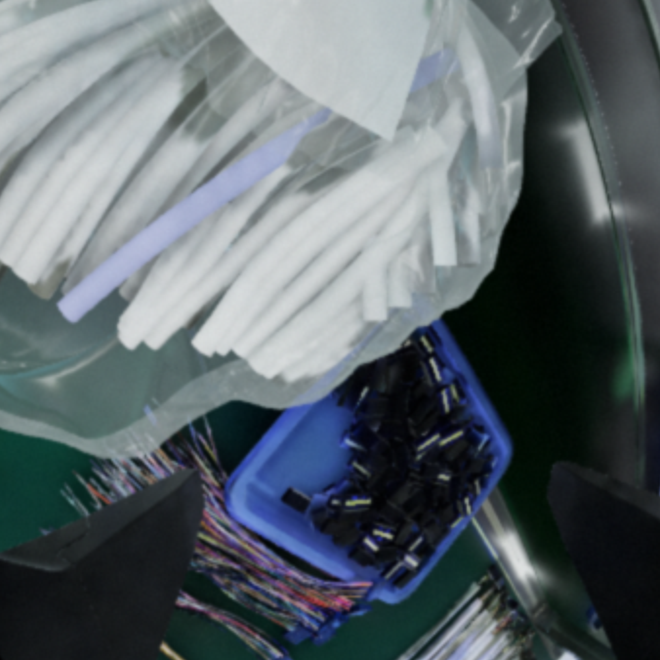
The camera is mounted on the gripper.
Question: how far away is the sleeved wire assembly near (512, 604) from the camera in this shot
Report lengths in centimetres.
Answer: Around 50.0 centimeters.

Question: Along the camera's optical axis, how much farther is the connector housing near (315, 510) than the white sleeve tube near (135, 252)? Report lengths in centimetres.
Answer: Around 13.8 centimeters.

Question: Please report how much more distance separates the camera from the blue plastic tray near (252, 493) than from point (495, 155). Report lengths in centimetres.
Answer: Around 11.3 centimeters.

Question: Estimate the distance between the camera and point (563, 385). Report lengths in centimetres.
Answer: Around 51.6 centimeters.

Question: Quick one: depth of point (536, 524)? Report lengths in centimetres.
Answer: Around 56.6 centimeters.

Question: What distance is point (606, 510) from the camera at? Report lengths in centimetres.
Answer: Around 7.8 centimeters.

